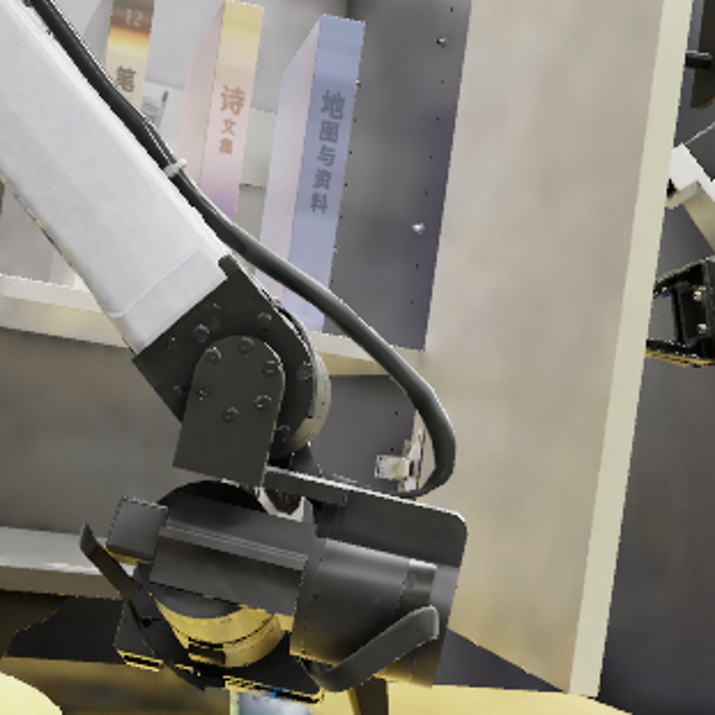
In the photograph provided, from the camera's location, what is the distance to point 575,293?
715 millimetres

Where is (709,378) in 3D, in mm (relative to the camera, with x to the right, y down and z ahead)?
(484, 31, 1800)

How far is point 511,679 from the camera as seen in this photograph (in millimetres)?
1802

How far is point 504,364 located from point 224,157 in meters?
0.287

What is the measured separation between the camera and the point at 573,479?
675 millimetres

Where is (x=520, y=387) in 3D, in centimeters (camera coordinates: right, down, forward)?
(9.8, 1.9, 77.6)

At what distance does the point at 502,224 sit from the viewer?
86.2cm

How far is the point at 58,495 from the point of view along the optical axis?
1153 millimetres

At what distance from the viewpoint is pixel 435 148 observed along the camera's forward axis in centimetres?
108.6

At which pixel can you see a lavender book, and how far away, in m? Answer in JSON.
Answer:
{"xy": [295, 205], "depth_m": 0.993}

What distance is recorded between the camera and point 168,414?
3.952ft

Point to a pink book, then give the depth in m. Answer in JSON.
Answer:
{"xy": [205, 132], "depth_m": 0.959}

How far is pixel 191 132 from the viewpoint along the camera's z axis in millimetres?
1029
